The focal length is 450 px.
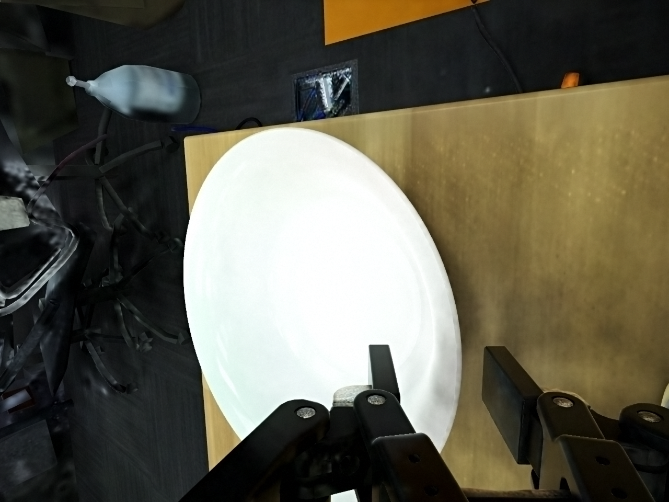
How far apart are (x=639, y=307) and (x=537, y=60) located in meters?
0.803

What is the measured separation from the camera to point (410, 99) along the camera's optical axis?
3.253ft

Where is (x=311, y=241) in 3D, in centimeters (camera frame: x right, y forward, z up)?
(-1.2, 23.7, 0.5)

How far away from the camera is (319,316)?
0.241m

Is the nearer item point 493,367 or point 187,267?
point 493,367

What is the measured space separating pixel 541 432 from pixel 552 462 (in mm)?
18

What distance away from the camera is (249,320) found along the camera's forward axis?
0.814 ft

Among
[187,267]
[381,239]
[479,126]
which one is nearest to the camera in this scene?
[479,126]

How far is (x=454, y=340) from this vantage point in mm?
140

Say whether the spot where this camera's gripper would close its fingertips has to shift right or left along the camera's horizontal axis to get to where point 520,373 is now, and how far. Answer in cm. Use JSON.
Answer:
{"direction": "right", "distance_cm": 2.1}

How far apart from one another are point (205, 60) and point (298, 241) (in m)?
1.408

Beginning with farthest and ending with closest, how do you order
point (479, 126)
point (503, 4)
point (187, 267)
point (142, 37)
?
point (142, 37)
point (503, 4)
point (187, 267)
point (479, 126)

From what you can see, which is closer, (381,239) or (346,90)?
(381,239)

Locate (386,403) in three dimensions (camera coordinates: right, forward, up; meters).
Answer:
(0.013, 0.115, -0.039)

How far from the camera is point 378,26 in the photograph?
1018 mm

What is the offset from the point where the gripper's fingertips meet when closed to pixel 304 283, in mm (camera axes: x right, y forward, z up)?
(-53, 80, 25)

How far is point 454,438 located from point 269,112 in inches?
47.67

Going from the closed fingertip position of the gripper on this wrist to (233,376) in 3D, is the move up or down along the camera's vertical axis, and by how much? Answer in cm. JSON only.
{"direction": "down", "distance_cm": 2.3}

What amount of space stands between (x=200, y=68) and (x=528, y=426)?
1.572 m

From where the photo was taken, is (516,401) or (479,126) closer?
(516,401)

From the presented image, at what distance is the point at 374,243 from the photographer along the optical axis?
0.210 meters

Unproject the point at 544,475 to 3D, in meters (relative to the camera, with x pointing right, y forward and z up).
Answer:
(0.050, 0.108, -0.054)

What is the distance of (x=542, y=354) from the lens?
0.565 ft

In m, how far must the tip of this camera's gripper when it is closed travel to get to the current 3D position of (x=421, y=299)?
0.039

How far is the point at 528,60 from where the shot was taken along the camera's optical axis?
82.5 centimetres

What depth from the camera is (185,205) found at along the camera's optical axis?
5.406 feet

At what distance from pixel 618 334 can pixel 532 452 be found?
5.9 centimetres
